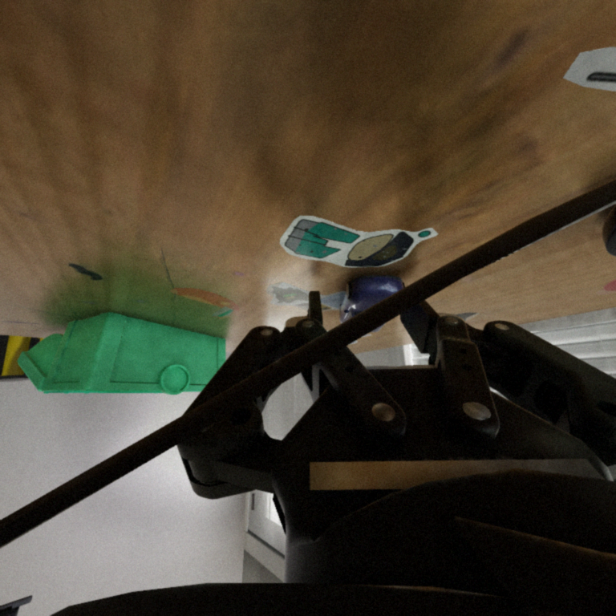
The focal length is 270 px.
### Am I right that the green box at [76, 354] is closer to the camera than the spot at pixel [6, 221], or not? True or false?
false

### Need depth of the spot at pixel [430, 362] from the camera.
129mm

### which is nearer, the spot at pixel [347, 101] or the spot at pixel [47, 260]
the spot at pixel [347, 101]

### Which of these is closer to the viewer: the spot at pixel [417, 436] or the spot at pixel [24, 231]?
the spot at pixel [417, 436]

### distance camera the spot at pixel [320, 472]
60mm

